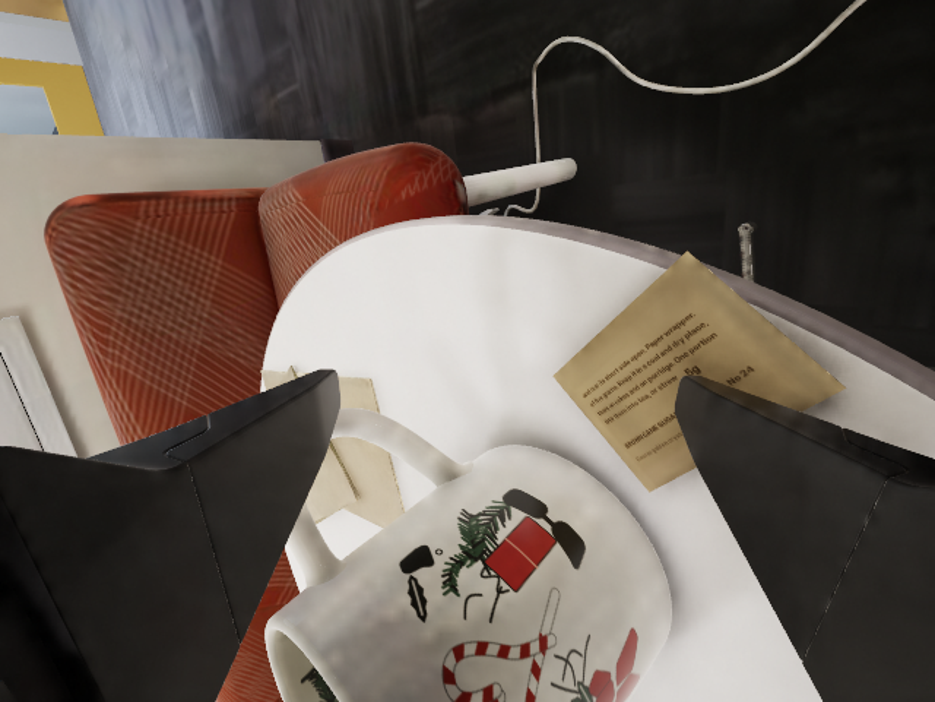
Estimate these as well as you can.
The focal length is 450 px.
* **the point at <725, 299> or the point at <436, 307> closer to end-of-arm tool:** The point at <725, 299>
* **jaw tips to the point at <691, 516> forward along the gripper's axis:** 14mm
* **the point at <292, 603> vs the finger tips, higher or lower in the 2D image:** Lower
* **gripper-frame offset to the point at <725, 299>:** 56mm right, then 21mm up, then 13mm forward
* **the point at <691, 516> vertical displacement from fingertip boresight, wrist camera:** 52mm down
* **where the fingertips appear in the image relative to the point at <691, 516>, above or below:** Above
